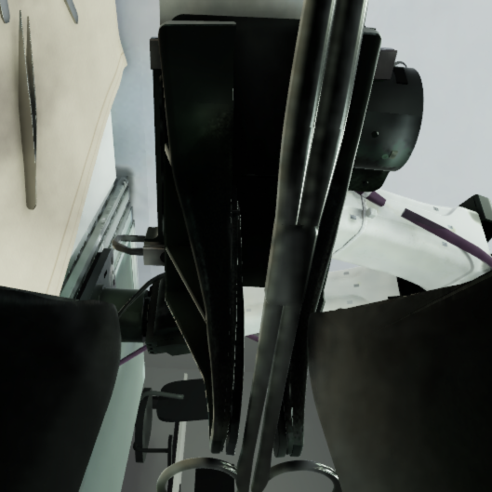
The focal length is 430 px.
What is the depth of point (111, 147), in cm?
59.8
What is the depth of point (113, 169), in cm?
62.1
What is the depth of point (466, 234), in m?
0.342
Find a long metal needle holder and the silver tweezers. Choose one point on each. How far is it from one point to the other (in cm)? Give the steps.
Long metal needle holder: at (310, 165), depth ≈ 7.4 cm
Silver tweezers: at (26, 79), depth ≈ 30.5 cm
Offset in the image plane ≈ 19.1 cm
Depth offset = 30.5 - 7.4 = 23.1 cm
Total distance = sqrt(offset in the image plane^2 + depth offset^2) = sqrt(19.1^2 + 23.1^2) = 30.0 cm
